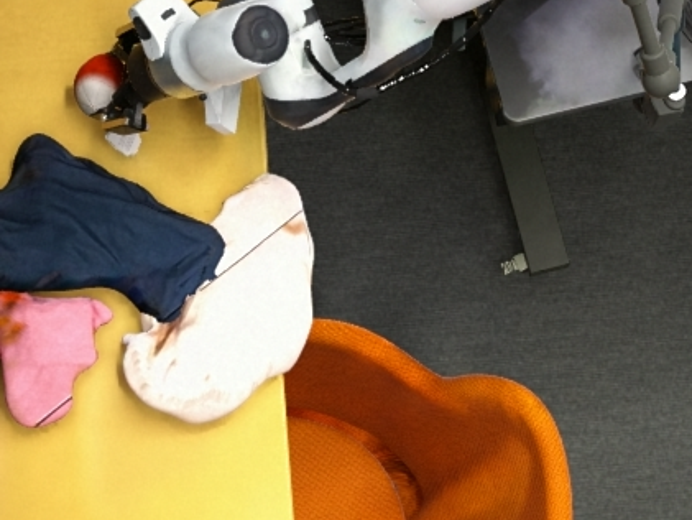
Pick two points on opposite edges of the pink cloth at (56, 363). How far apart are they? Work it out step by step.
Real size ≈ 15.6 cm
Endpoints: (56, 298), (56, 420)
Apparent size = 420 − 298 = 122 px
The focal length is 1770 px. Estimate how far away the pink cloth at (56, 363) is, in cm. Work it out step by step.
Distance = focal length × real size ÷ apparent size = 1770 × 15.6 ÷ 122 = 226.3 cm
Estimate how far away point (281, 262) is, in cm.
224.9
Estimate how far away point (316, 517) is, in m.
2.50
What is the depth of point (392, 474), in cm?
261.3
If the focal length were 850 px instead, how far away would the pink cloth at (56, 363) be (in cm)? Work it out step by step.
Distance = focal length × real size ÷ apparent size = 850 × 15.6 ÷ 122 = 108.7 cm
